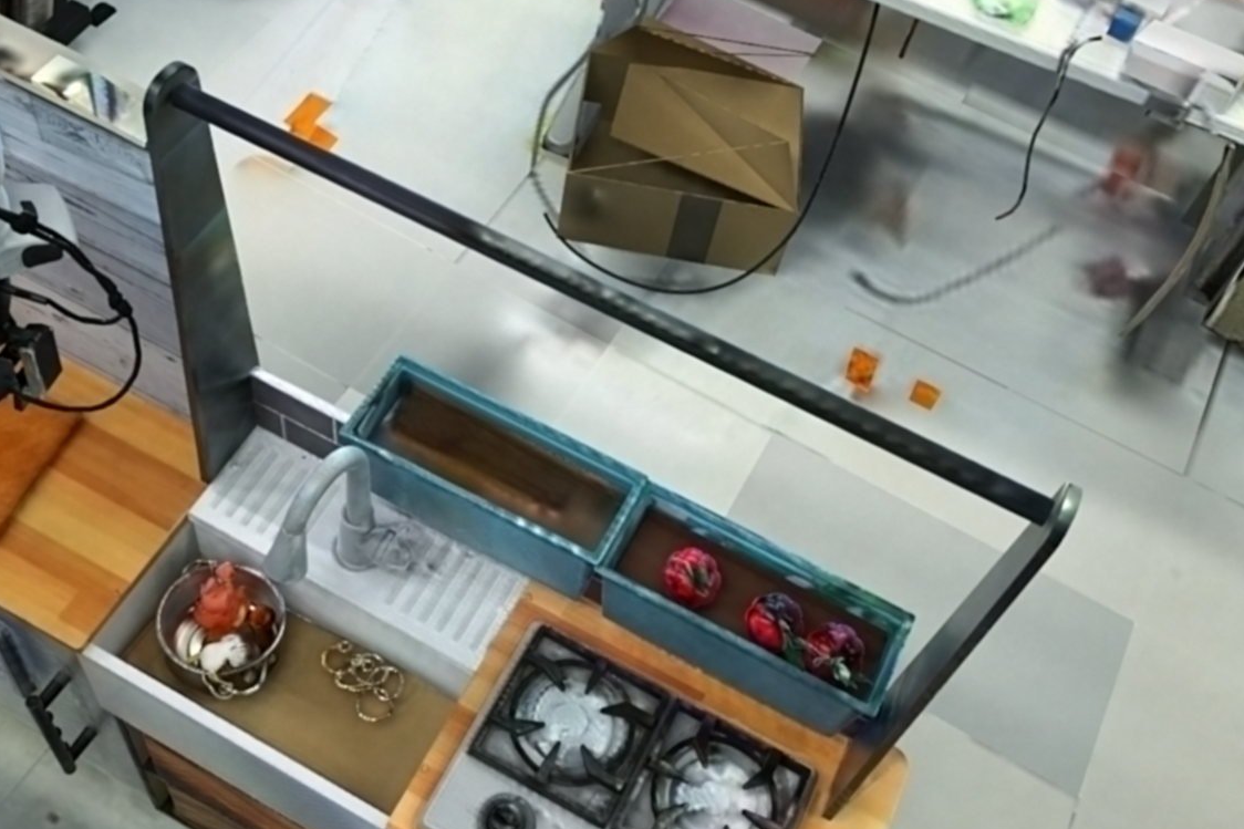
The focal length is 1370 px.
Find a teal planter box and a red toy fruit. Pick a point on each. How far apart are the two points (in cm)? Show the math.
Teal planter box: pixel (433, 459), depth ≈ 126.4 cm
Red toy fruit: pixel (686, 576), depth ≈ 118.1 cm
Difference in the image plane ≈ 24.4 cm
Depth difference = 126.4 - 118.1 = 8.3 cm
Distance = sqrt(difference in the image plane^2 + depth difference^2) = sqrt(24.4^2 + 8.3^2) = 25.8 cm
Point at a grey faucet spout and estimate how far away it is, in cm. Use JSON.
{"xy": [291, 532], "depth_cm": 115.0}
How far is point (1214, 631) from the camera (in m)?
2.05
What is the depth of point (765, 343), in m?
2.28
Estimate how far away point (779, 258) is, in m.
2.33
